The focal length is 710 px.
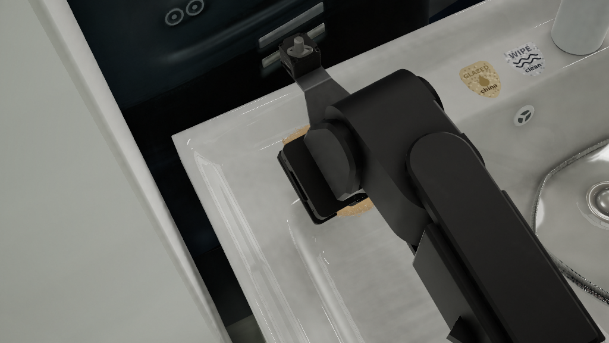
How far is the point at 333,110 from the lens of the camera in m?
0.47

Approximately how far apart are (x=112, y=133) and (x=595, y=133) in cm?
67.3

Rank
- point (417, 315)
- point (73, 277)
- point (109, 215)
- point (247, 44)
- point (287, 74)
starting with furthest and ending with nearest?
point (287, 74), point (247, 44), point (417, 315), point (73, 277), point (109, 215)

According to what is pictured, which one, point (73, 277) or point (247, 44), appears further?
point (247, 44)

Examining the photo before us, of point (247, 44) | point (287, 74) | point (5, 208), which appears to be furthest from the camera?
point (287, 74)

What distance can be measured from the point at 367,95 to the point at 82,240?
0.20 metres

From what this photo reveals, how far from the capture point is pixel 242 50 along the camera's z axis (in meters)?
0.83

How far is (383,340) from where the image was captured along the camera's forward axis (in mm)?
652

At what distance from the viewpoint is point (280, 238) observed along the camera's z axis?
0.67 m

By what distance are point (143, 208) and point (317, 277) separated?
0.29 metres

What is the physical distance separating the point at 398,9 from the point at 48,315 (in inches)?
26.81

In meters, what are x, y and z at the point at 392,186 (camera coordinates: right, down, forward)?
(0.054, 0.009, 0.435)

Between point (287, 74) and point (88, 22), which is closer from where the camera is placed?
point (88, 22)

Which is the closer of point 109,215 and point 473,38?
point 109,215

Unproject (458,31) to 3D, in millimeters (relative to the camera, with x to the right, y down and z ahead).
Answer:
(164, -149, 758)

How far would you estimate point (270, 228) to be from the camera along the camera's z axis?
2.213 feet

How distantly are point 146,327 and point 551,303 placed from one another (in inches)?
11.80

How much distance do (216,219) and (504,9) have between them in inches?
15.16

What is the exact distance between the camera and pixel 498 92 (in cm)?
74.2

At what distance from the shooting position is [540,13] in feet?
2.57

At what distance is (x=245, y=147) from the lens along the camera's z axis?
0.72 metres

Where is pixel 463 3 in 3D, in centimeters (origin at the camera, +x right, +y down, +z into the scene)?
(29.3, -31.0, 131.1)

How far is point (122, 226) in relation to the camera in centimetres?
41.8
